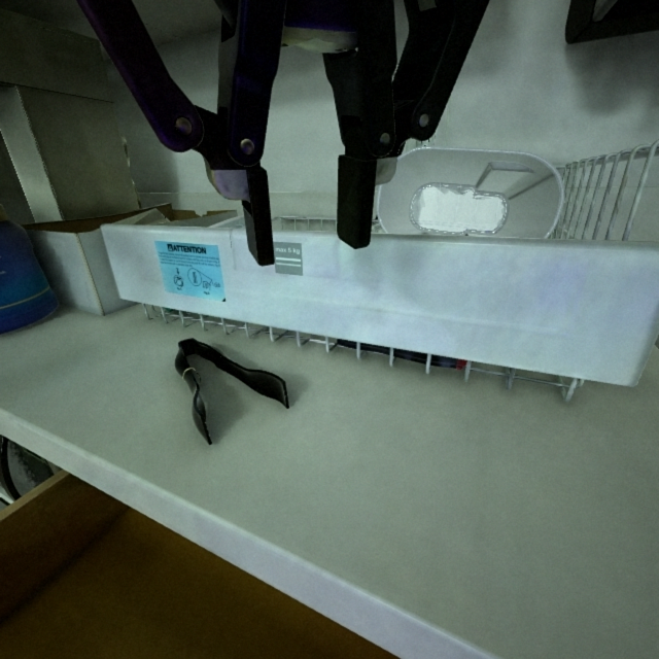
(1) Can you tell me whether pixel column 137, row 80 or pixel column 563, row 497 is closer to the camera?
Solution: pixel column 137, row 80
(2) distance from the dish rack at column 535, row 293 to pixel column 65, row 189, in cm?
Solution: 82.6
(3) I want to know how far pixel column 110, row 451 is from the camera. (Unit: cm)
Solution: 23.6
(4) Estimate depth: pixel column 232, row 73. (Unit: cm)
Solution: 9.8
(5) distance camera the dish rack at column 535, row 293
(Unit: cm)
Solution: 23.5
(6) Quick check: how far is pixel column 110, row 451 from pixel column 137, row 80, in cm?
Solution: 23.9
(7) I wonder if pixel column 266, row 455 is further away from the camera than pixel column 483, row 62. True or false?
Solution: False.
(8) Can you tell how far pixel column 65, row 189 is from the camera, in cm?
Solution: 64.8
